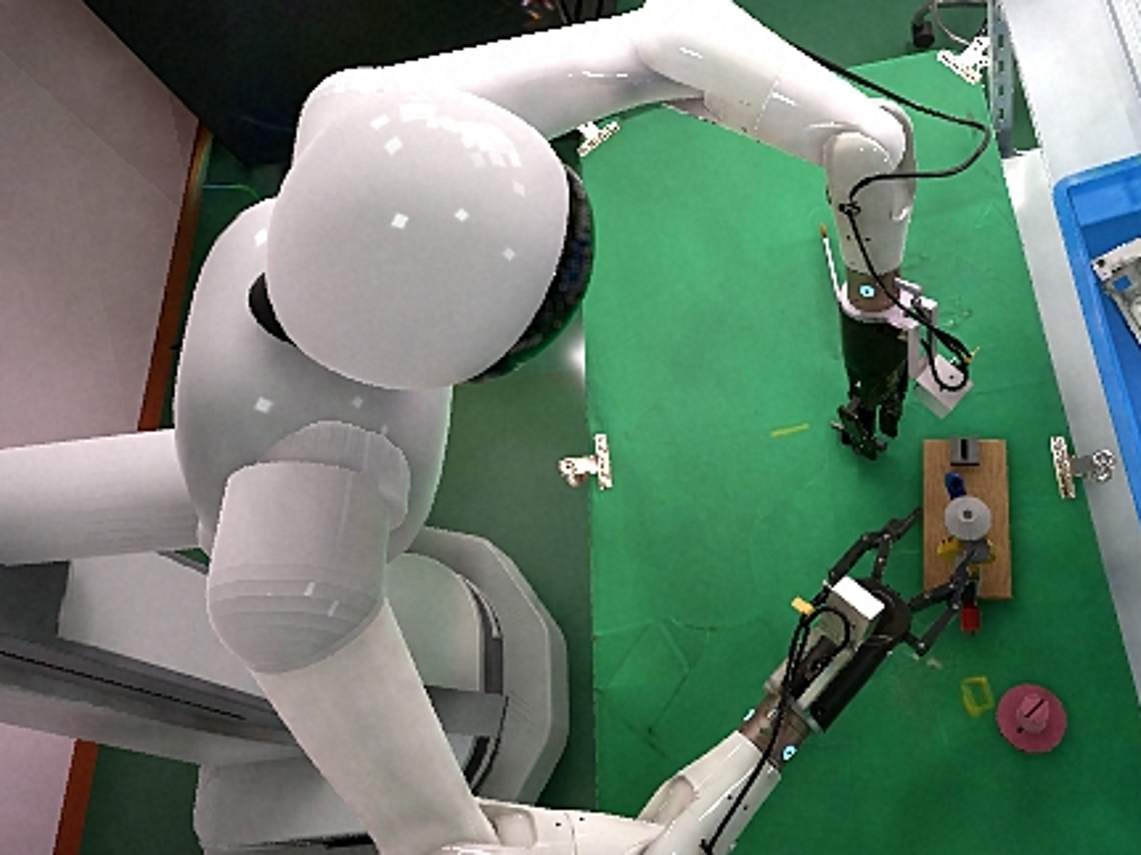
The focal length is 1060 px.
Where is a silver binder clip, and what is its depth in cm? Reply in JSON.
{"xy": [1089, 472], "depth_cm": 125.5}
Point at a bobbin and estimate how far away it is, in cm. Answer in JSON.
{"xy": [1031, 713], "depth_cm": 107.6}
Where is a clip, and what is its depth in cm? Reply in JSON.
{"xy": [599, 456], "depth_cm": 138.0}
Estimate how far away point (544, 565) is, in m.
2.217
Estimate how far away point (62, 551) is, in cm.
114.4
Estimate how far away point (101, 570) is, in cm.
132.1
